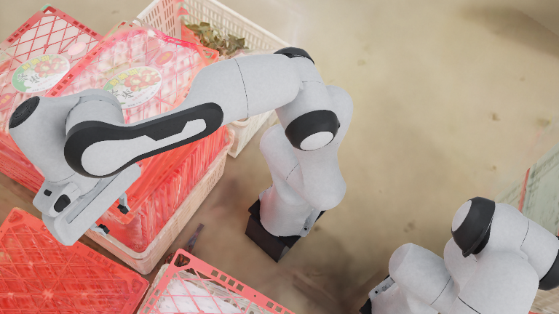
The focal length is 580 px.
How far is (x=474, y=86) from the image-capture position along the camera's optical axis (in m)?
2.286

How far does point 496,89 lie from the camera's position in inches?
90.24

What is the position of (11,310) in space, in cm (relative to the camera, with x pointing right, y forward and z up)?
(-67.8, 147.5, -38.7)

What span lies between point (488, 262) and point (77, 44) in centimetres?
127.8

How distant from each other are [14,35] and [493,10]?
6.151 feet

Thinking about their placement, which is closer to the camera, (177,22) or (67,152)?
(67,152)

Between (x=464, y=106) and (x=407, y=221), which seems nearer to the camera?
(x=407, y=221)

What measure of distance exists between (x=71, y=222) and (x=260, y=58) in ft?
1.477

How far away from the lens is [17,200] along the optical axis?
182.7 centimetres

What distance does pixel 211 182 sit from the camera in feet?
6.123

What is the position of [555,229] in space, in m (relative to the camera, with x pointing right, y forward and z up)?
(0.615, 1.300, -0.161)

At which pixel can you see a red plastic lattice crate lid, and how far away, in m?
(247, 292), 1.342 m

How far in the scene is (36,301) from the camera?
4.936ft

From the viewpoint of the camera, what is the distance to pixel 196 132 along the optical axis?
38.41 inches

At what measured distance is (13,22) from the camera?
6.961 ft

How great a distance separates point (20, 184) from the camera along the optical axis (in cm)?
185.3

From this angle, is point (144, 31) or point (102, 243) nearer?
point (144, 31)

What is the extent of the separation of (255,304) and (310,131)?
0.631 metres
